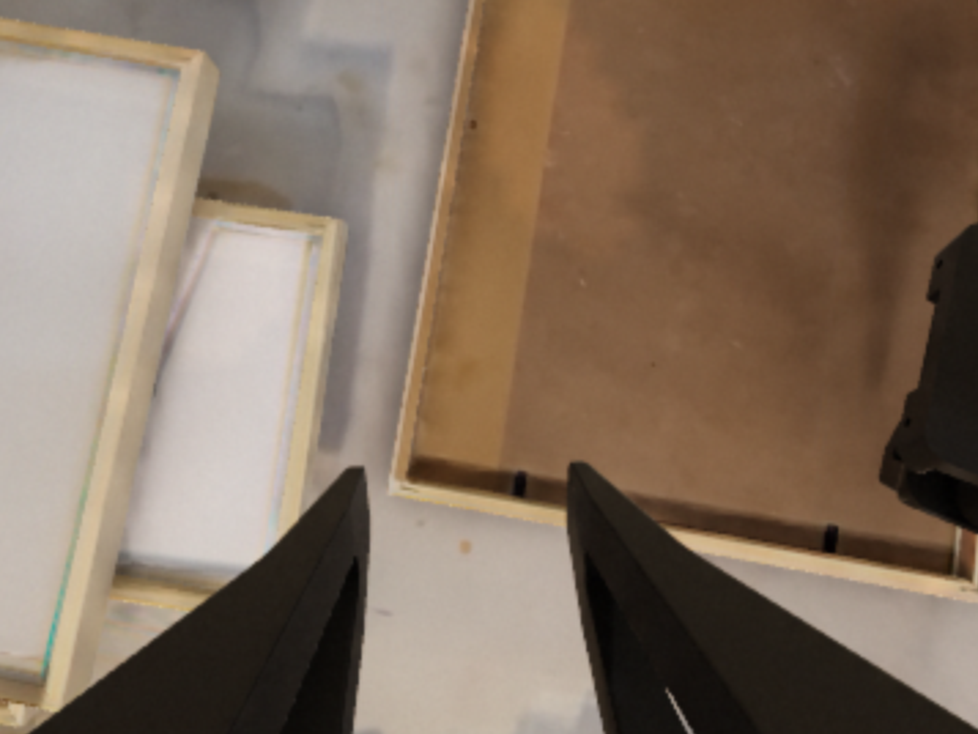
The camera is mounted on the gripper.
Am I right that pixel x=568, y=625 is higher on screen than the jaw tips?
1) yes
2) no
2) no
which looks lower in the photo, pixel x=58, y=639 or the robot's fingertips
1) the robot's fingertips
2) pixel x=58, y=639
2) pixel x=58, y=639
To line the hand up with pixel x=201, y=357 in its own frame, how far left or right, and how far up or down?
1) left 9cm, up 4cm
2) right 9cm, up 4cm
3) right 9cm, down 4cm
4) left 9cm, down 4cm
4) left 9cm, down 4cm
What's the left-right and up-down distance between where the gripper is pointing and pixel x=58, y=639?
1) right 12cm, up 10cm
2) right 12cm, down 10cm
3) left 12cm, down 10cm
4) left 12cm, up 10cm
3) left 12cm, down 10cm
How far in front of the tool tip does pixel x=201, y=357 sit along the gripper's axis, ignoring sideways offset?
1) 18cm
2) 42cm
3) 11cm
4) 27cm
3) 11cm
